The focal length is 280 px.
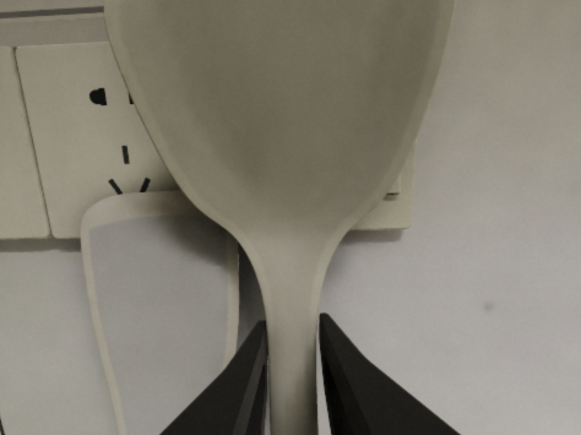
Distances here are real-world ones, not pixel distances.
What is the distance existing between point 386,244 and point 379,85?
3.10 inches

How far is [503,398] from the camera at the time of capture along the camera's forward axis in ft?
0.498

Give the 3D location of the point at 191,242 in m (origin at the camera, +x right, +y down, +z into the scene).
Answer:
(-0.044, 0.011, 0.124)

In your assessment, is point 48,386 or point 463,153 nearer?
point 463,153

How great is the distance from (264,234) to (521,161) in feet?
0.402

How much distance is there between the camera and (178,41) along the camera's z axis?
7.9 cm

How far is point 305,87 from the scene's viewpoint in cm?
8.5

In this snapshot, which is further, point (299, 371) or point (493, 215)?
point (493, 215)

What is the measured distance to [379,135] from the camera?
0.293ft

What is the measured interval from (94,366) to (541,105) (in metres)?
0.261

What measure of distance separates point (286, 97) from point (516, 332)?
0.164m

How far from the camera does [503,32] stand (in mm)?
119

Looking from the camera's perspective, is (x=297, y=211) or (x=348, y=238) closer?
(x=297, y=211)

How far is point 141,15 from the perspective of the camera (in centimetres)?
7.6

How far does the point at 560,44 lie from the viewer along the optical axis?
0.391ft

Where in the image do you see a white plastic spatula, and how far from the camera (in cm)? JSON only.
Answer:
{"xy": [271, 59], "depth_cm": 8.1}

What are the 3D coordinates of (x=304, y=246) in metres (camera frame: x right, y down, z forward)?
(0.005, 0.011, 0.106)

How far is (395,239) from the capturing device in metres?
0.137
